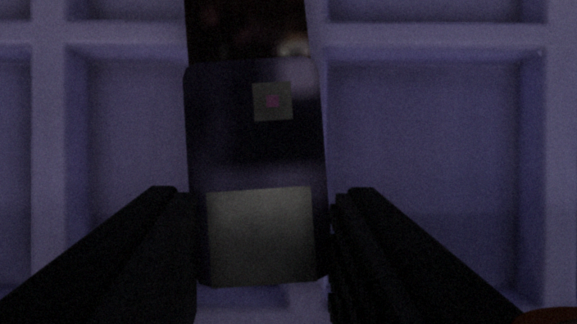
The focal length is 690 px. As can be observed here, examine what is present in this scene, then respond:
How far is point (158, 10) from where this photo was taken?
6.19 inches

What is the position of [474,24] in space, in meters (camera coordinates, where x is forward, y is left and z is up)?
(0.146, -0.039, 0.029)

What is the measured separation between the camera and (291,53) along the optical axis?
112 millimetres

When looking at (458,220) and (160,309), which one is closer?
(160,309)

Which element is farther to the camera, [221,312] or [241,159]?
[221,312]

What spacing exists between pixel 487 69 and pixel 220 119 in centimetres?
7.5

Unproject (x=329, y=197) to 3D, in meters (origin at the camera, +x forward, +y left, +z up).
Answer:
(0.158, -0.009, -0.008)

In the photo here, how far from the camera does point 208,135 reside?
0.362 ft

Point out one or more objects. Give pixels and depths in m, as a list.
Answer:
- dark board (246, 182): 0.110 m

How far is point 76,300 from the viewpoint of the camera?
57 mm

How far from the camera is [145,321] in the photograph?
0.064 m

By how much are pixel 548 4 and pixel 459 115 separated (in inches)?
1.19

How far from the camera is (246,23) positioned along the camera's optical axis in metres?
0.112

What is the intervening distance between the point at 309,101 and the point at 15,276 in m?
0.089

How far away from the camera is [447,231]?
15.9 cm

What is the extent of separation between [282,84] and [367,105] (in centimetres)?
5.1

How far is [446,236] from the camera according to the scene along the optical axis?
159mm
